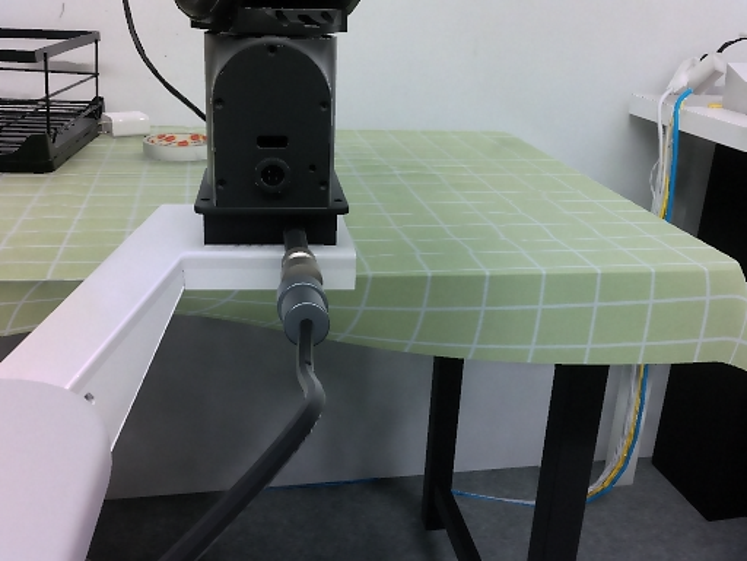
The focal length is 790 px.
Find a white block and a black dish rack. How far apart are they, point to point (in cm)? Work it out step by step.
White block: at (137, 124), depth ≈ 104.6 cm
Black dish rack: at (69, 37), depth ≈ 107.4 cm
Offset in the image plane ≈ 16.1 cm
Depth offset = 107.4 - 104.6 = 2.8 cm
Total distance = √(offset in the image plane² + depth offset²) = √(16.1² + 2.8²) = 16.3 cm
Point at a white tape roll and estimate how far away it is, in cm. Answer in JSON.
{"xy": [164, 142], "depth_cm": 99.6}
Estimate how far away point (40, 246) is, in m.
0.637
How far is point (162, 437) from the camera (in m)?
1.378
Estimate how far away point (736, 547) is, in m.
1.360
